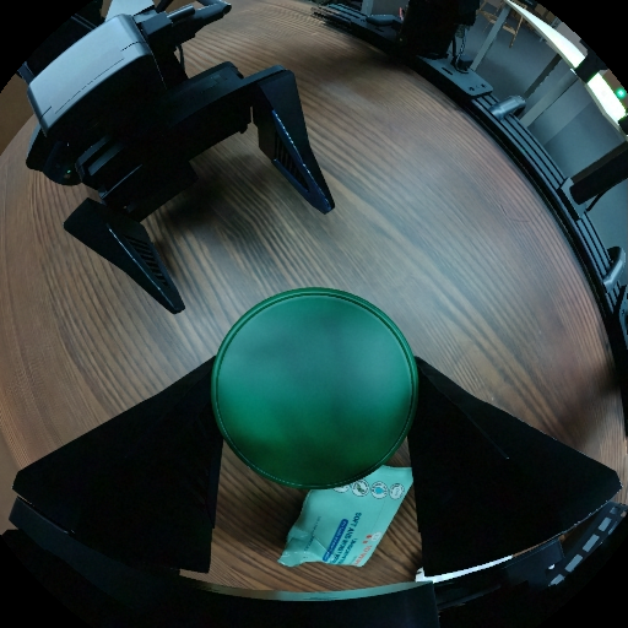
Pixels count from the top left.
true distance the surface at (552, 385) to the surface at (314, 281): 25.4 cm.
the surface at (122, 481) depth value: 3.2 cm.
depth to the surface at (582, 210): 17.1 cm.
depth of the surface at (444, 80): 18.6 cm.
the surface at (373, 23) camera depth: 18.4 cm.
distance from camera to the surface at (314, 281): 18.3 cm.
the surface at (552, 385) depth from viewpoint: 18.0 cm.
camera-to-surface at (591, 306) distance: 19.0 cm.
